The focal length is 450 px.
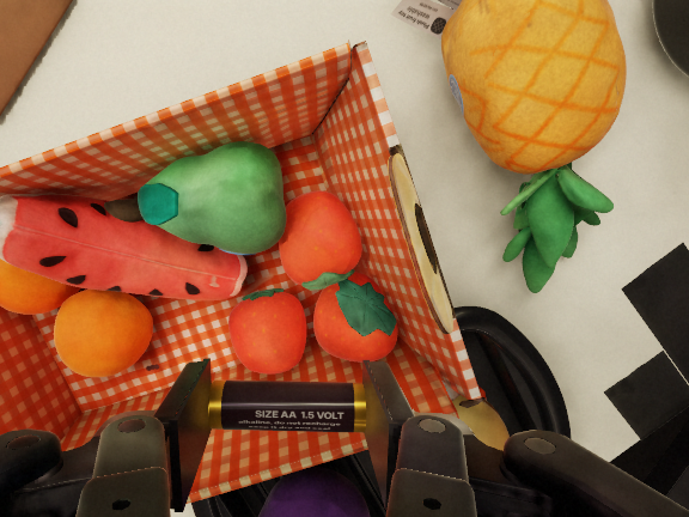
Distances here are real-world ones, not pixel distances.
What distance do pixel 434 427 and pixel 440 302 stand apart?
0.106m

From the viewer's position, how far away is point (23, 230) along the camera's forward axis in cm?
19.0

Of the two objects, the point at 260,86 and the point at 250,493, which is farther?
the point at 250,493

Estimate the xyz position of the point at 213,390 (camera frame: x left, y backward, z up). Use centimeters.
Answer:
(3.9, -12.8, -3.9)

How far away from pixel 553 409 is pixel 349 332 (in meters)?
0.157

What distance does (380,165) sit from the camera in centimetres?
20.8

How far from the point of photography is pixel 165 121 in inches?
7.34

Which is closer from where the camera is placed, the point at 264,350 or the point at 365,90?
the point at 365,90

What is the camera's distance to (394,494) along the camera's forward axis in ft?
0.212

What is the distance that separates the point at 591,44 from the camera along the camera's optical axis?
216 millimetres

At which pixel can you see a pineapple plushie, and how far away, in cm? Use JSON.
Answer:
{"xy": [520, 104], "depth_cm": 22.5}

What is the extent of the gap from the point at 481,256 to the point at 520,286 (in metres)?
0.036

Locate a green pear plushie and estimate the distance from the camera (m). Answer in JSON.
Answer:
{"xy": [212, 183], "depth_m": 0.215}

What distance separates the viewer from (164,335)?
290 millimetres

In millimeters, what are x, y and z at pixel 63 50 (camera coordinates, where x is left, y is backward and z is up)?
(174, -262, 129)

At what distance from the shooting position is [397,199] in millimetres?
168

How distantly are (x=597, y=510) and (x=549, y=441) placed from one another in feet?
0.056

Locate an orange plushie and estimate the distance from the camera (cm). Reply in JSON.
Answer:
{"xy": [98, 340], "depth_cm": 23.6}

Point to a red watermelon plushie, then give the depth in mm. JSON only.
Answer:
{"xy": [81, 229], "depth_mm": 211}

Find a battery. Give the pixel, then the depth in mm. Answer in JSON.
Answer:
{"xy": [274, 408], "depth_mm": 127}

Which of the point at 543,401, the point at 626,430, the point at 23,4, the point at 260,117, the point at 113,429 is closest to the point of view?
the point at 113,429

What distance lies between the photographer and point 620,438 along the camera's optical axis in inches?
13.95
